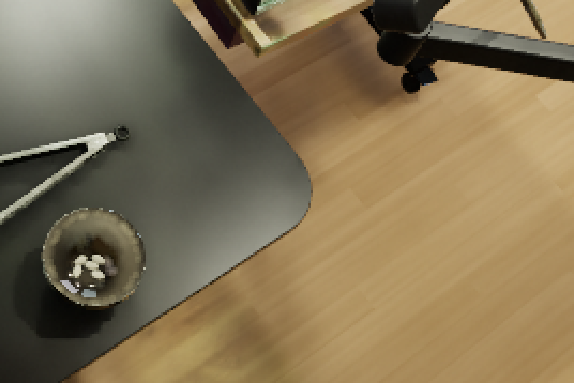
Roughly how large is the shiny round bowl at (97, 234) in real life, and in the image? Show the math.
Real size: about 12.0 cm
Opposite edges: (94, 208), (94, 310)
Apparent size = 310 - 208 = 102 px
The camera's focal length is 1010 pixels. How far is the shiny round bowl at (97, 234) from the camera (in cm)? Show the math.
Depth = focal length * real size / apparent size = 1010 * 12.0 / 102 = 118.8 cm
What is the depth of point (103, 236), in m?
1.243
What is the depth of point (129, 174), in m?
1.315
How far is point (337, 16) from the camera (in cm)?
145.5
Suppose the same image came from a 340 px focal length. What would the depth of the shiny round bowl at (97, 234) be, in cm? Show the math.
Depth = focal length * real size / apparent size = 340 * 12.0 / 102 = 40.0 cm
